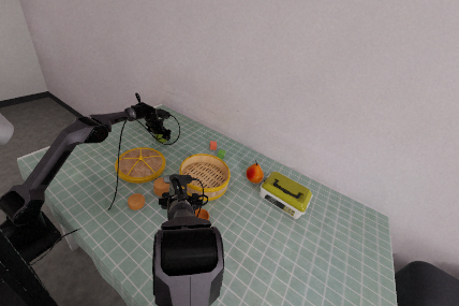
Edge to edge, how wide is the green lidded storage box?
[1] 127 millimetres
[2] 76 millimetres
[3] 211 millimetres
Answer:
[1]
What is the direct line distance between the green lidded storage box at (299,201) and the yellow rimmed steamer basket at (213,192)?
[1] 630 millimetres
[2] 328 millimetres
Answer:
[2]
